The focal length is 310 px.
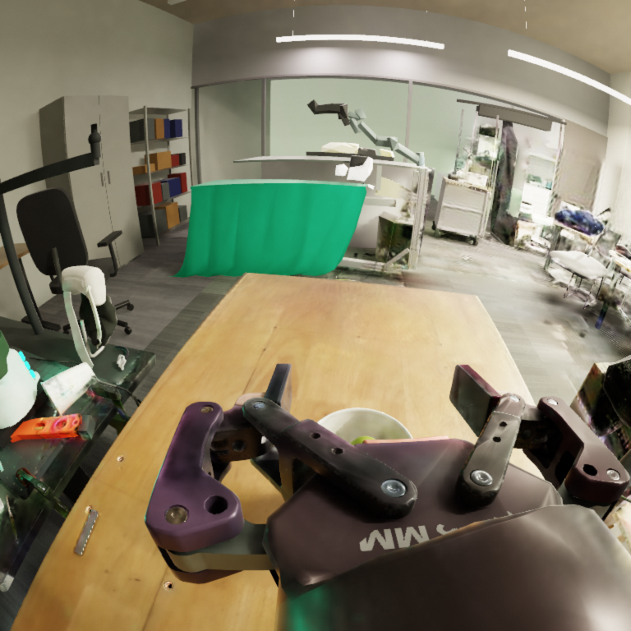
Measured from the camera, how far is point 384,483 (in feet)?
0.217

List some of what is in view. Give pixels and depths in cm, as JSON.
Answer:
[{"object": "headset", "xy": [95, 315], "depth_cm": 51.0}, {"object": "orange spirit level", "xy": [52, 428], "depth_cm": 38.6}]

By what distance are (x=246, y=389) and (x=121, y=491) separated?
0.744 ft

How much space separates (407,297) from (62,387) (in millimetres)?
739

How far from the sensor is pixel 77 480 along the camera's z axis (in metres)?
0.548

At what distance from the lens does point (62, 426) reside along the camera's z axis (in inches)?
16.01

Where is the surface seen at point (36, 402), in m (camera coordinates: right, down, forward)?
(-0.543, 0.169, 0.417)

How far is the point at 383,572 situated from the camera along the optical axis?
32mm

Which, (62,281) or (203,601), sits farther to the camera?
(62,281)

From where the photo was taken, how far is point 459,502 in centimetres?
6.4

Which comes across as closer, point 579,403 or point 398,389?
point 398,389

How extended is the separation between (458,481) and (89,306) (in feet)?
2.396

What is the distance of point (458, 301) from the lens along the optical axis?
0.680 m

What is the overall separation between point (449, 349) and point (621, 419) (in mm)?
490

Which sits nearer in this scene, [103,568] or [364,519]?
[364,519]

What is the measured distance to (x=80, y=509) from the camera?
236mm

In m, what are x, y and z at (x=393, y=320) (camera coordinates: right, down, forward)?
(0.154, 0.009, 0.605)

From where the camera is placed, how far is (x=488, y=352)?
20.27 inches
